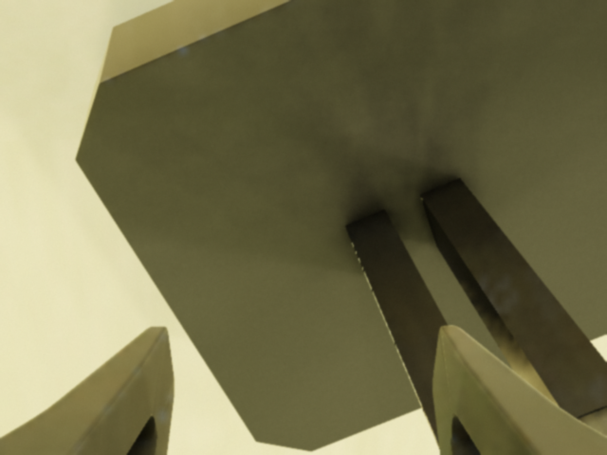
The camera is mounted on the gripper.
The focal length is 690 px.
From the viewpoint of this photo, the surface at (136, 155) is 71.4 cm away.
The distance between the camera and the surface at (256, 278) comes out to 81.9 cm.
Judging by eye, the surface at (531, 422) is 7.7 cm from the camera.
The direct distance between the surface at (531, 422) and the surface at (316, 413) works out to 91.0 cm.
Measured in 3D, the distance from the surface at (523, 175) to the surface at (193, 92) is 39.5 cm.
Taking the surface at (111, 385) as the reference, the surface at (316, 413) is farther away by 86.8 cm.
